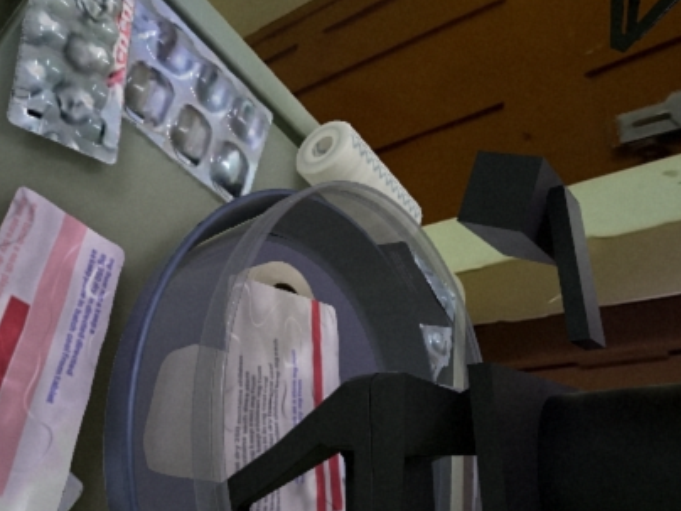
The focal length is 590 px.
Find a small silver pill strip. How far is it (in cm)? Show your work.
Pixel: (96, 16)
Opposite edges: (20, 39), (128, 58)
Size in pixels = √((128 - 20)² + (58 - 39)²) = 110 px
Actual size ≈ 3.9 cm
Depth = focal length · actual size / size in pixels = 590 · 3.9 / 110 = 20.9 cm
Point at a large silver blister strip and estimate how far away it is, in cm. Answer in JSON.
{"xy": [160, 59], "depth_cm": 24.7}
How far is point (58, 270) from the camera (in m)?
0.181
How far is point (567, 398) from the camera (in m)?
0.162
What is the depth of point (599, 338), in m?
0.174
